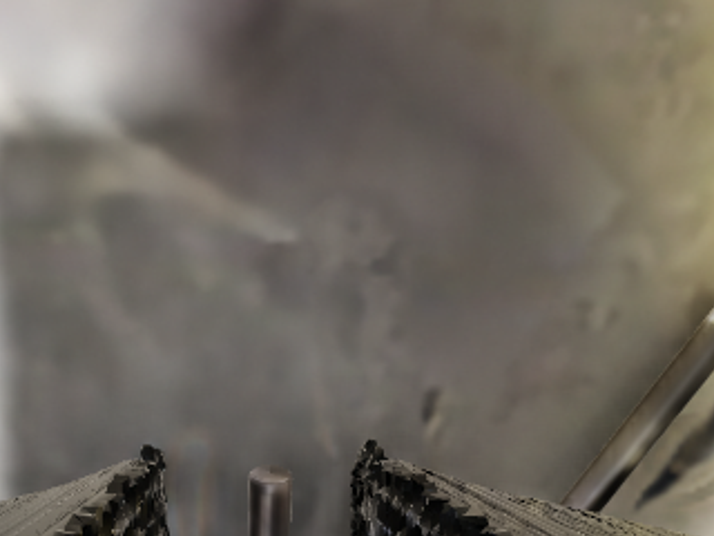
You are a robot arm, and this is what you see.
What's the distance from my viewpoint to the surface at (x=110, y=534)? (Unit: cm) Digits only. 8.1
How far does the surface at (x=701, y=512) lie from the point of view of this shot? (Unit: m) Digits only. 0.149
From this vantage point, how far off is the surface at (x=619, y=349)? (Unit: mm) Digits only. 141
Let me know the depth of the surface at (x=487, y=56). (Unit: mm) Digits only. 129
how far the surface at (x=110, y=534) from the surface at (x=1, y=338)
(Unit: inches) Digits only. 2.3
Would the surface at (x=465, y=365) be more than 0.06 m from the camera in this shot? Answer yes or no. yes
